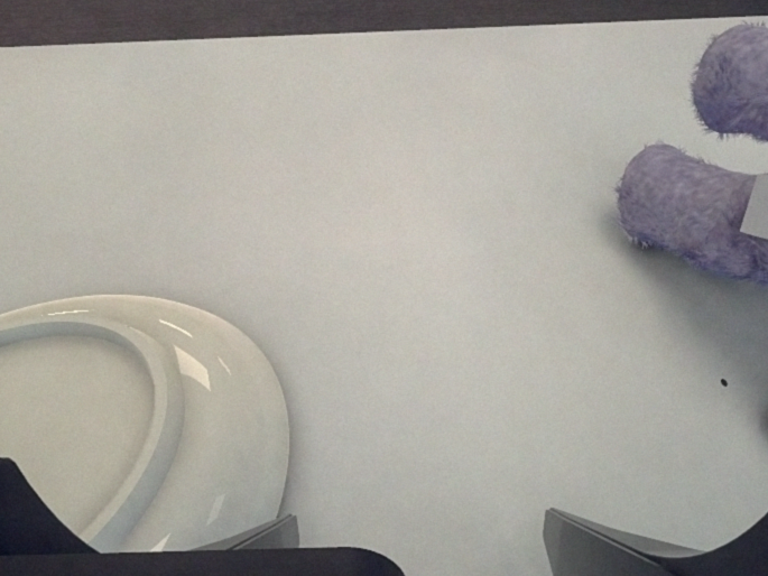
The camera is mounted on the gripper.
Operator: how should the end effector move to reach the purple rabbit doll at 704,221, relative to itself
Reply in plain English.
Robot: 13.8 centimetres to the right, 5.8 centimetres up and 11.3 centimetres forward, relative to the hand.
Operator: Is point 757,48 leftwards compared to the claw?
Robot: No.
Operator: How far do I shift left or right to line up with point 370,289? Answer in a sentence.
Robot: It's 2.6 centimetres to the left.
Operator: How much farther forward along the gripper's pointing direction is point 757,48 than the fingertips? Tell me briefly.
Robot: 15.4 centimetres ahead.
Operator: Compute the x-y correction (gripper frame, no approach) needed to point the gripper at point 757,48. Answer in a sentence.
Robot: The alignment correction needed for point 757,48 in the gripper frame is 17.1 centimetres to the right and 13.5 centimetres up.
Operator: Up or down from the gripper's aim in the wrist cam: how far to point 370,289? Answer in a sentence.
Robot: Go 1.4 centimetres up.
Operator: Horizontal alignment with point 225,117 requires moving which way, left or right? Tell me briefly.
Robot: Left!
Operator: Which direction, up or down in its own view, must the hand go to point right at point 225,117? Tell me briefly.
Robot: Up, toward point 225,117.
